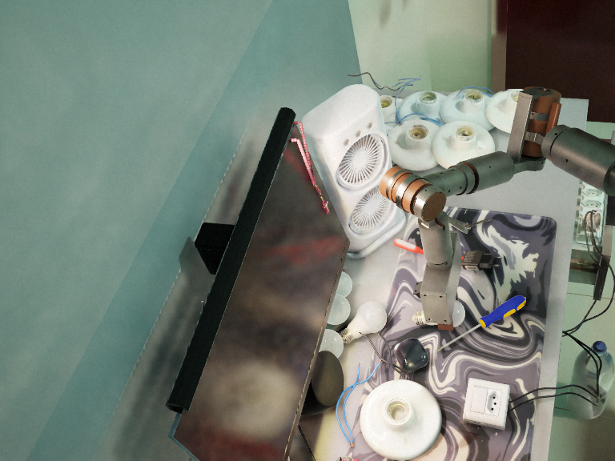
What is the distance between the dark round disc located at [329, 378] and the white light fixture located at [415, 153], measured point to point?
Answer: Roughly 0.6 metres.
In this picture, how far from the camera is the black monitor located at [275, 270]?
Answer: Roughly 1.1 metres from the viewpoint.
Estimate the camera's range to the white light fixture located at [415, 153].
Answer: The depth is 1.6 metres.
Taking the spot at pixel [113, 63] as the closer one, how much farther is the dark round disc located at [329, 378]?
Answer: Around 0.5 metres, I think.
